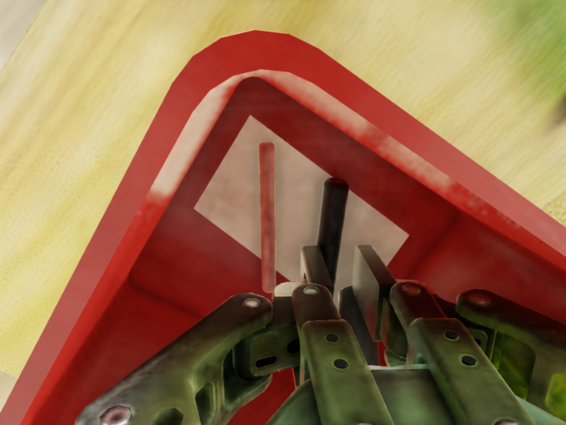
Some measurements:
what depth is the dark pen at [331, 247] at
Measure in mm. Answer: The distance from the camera to the dark pen at [331, 247] is 161 millimeters.
What's the camera depth reading for the thin reddish-pink rod at [266, 248] (mm)? Answer: From the viewpoint of this photo, the thin reddish-pink rod at [266, 248] is 163 millimeters away.
how much further is the spot at [35, 148] than the spot at [448, 166] from the cam
Measure in mm. Answer: Along the optical axis, the spot at [35, 148] is offset behind the spot at [448, 166] by 85 millimeters.
What distance separates the spot at [38, 300] from the camera (mm)? Answer: From where the picture was taken, the spot at [38, 300] is about 175 millimeters away.
Distance between the thin reddish-pink rod at [266, 248] and the dark pen at [331, 247] please
Measure in mm. Answer: Taking depth into account, the thin reddish-pink rod at [266, 248] and the dark pen at [331, 247] are 26 millimeters apart.
Tell me how far into the scene the spot at [182, 87] sits, measured from the camera. Measure in mm. Answer: The distance between the lens and the spot at [182, 87] is 54 millimeters.
